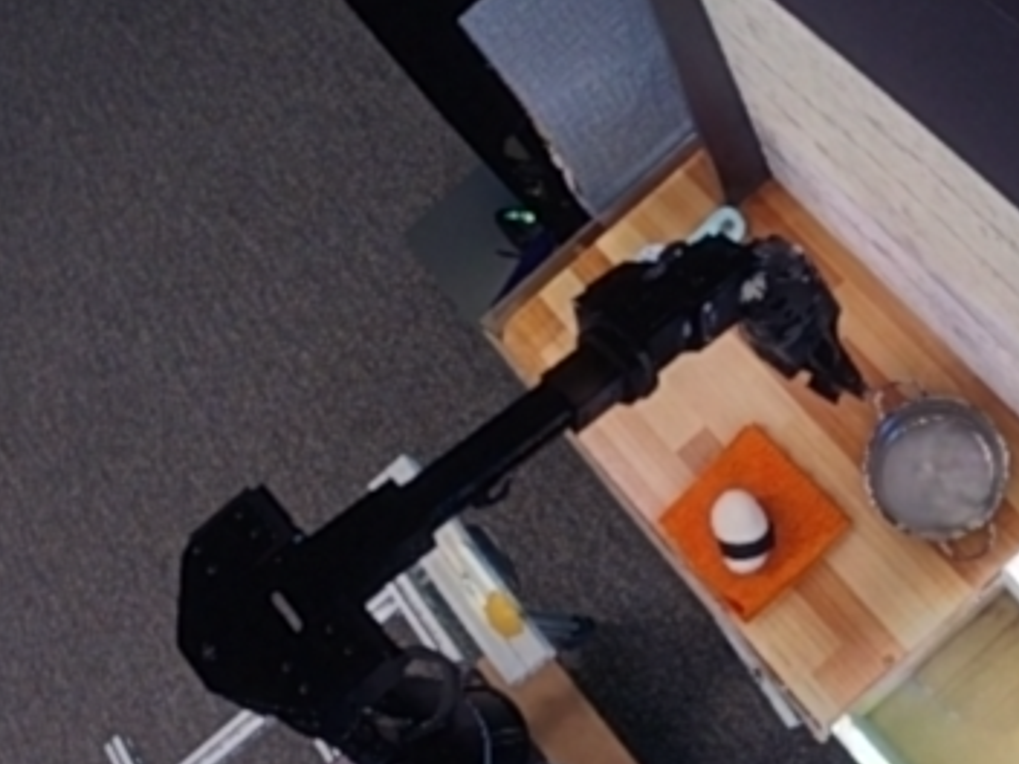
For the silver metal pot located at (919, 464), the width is 10 cm.
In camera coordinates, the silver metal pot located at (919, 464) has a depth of 72 cm.
